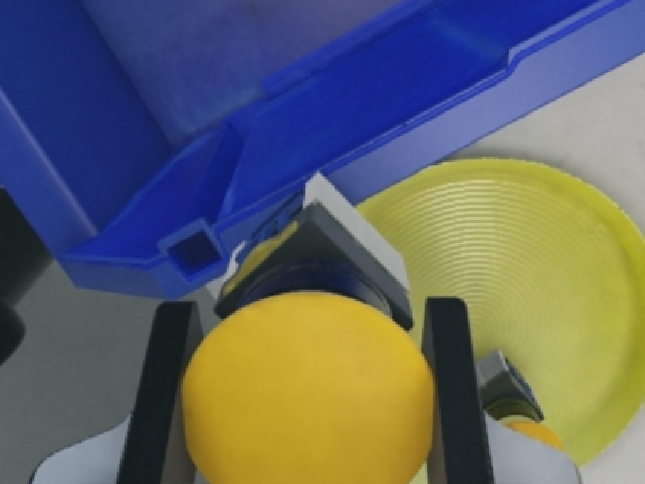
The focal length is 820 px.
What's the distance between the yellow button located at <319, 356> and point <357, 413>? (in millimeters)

11 mm

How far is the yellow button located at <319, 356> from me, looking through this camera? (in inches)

It's about 4.7 in away.

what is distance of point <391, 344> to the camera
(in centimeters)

Maybe 12.0 cm.

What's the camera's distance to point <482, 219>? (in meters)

The depth is 0.404 m.

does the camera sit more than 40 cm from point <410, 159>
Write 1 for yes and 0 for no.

0

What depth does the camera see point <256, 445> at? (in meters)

0.124 m, roughly.

